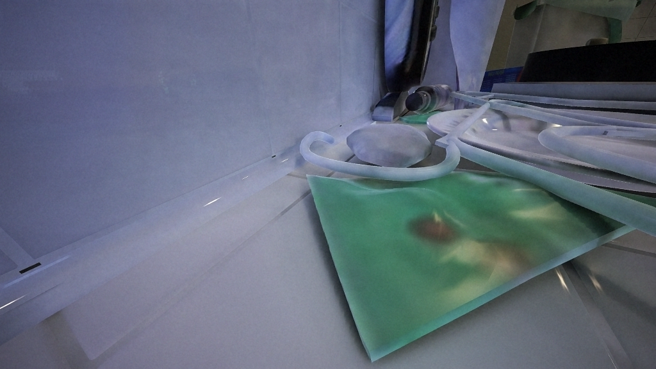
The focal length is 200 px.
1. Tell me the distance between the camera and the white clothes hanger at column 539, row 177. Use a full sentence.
In this image, the depth of the white clothes hanger at column 539, row 177 is roughly 0.078 m.
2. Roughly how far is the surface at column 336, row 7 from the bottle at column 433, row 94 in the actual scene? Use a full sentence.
The straight-line distance between the surface at column 336, row 7 and the bottle at column 433, row 94 is 0.199 m.
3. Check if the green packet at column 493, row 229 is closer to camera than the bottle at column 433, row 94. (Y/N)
Y
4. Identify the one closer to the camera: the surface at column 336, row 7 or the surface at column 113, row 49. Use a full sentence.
Between the surface at column 336, row 7 and the surface at column 113, row 49, the one that comes first in depth is the surface at column 113, row 49.
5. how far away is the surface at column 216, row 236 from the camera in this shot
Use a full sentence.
From where the picture was taken, the surface at column 216, row 236 is about 0.090 m away.
